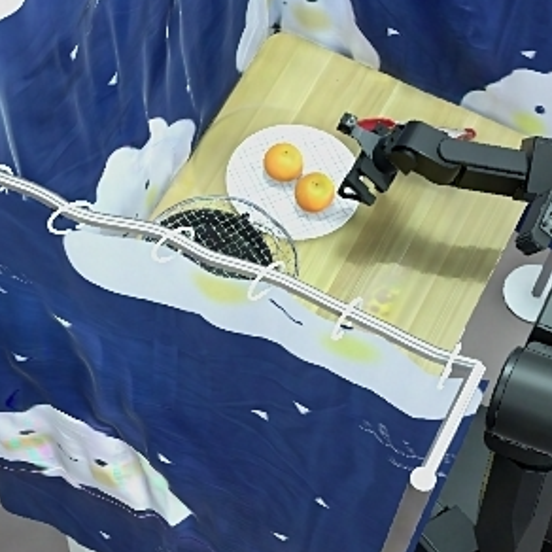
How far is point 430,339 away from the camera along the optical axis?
8.235 feet

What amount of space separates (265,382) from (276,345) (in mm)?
116

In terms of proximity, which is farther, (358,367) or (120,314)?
(120,314)

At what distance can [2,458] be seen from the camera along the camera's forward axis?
2.357 metres

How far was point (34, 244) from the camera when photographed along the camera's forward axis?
164.5cm

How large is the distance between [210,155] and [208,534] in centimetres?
76.3

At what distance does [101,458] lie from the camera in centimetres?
217.5

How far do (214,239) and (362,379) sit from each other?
90.8 centimetres

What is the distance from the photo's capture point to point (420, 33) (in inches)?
103.27

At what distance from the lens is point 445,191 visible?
8.750 feet

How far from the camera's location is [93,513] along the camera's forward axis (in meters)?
2.441

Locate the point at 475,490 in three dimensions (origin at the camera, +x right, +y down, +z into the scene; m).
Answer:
(0.410, 0.441, 2.891)

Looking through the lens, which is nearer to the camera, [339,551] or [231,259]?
[231,259]

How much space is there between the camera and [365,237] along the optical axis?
8.556ft

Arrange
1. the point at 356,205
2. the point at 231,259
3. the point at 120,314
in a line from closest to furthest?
1. the point at 231,259
2. the point at 120,314
3. the point at 356,205

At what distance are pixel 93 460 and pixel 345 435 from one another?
586 mm

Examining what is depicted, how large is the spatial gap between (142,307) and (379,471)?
36.9 cm

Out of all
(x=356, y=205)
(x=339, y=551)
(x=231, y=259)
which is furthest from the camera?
(x=356, y=205)

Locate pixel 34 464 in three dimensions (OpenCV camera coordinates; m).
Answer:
(-0.404, 0.315, 2.347)

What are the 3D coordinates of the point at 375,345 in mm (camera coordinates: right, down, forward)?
(106, 74, 1511)

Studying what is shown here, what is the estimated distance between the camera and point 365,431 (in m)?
1.715

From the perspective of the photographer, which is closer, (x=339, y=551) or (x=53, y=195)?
(x=53, y=195)

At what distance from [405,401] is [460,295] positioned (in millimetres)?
1011
